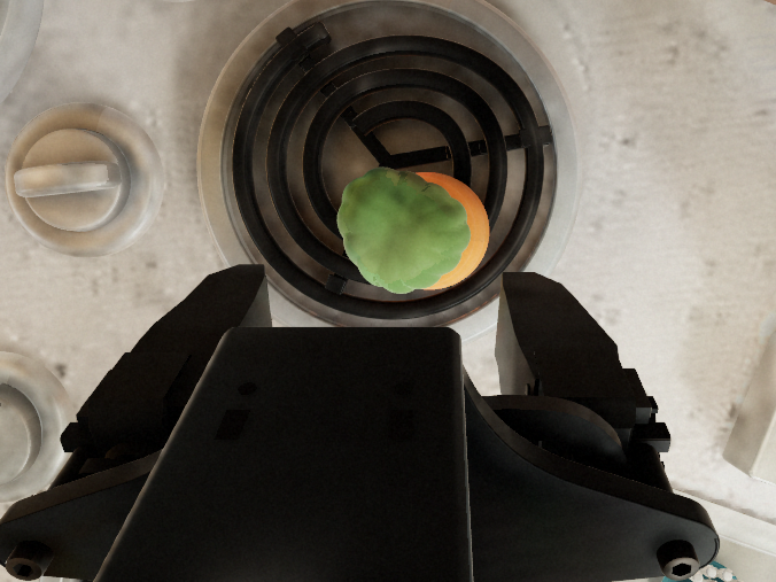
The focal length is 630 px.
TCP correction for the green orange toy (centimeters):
right by 0.6 / up by 0.7
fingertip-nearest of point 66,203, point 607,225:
point 607,225
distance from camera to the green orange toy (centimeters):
16.4
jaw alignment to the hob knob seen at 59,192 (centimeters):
left by 11.3 / up by 0.1
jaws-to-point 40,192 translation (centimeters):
left by 11.9 / up by 0.1 / forward by 6.7
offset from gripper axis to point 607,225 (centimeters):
right by 7.3 / down by 1.8
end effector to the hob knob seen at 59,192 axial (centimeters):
6.8
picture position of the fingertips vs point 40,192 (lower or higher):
lower
